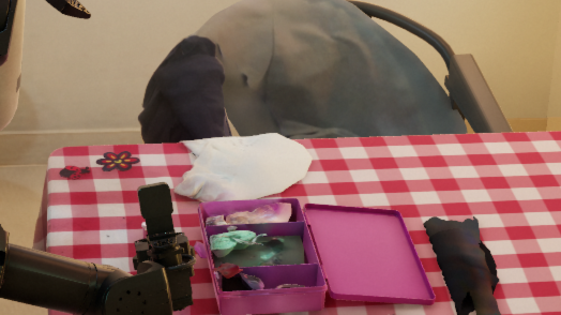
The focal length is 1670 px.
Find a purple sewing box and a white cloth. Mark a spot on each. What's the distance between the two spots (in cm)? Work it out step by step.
Purple sewing box: pixel (380, 258), depth ≈ 276.1 cm
White cloth: pixel (254, 171), depth ≈ 296.5 cm
Gap across the image ≈ 25.9 cm
Depth gap = 296.5 − 276.1 = 20.4 cm
Distance = √(gap across the image² + depth gap²) = √(25.9² + 20.4²) = 33.0 cm
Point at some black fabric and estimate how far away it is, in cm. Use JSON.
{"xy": [453, 241], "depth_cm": 281.1}
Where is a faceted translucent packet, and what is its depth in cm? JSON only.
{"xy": [257, 283], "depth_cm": 262.0}
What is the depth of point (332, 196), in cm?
295.9
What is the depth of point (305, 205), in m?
2.860
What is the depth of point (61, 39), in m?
4.422
